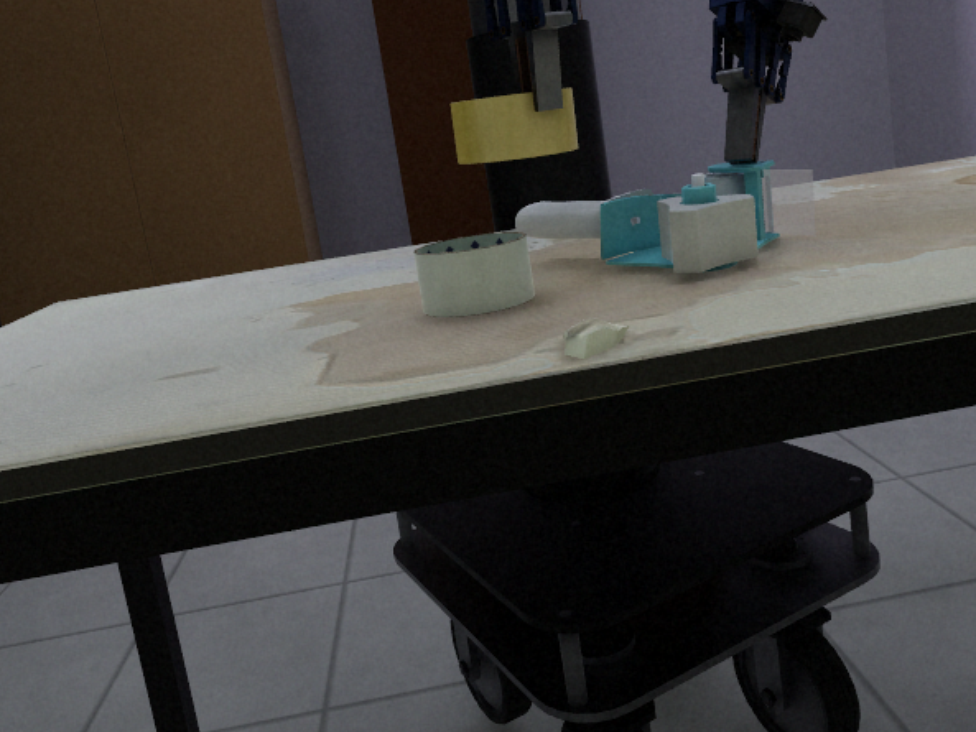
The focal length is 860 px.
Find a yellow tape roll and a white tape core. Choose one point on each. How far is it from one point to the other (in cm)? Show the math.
Yellow tape roll: pixel (507, 132), depth ≈ 62.8 cm
White tape core: pixel (491, 267), depth ≈ 57.4 cm
Offset in the image plane ≈ 9.9 cm
Depth offset = 62.8 - 57.4 = 5.4 cm
Distance = √(offset in the image plane² + depth offset²) = √(9.9² + 5.4²) = 11.3 cm
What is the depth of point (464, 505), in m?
1.131
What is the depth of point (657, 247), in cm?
69.1
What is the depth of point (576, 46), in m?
1.037
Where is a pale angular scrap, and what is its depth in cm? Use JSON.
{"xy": [583, 333], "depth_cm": 44.8}
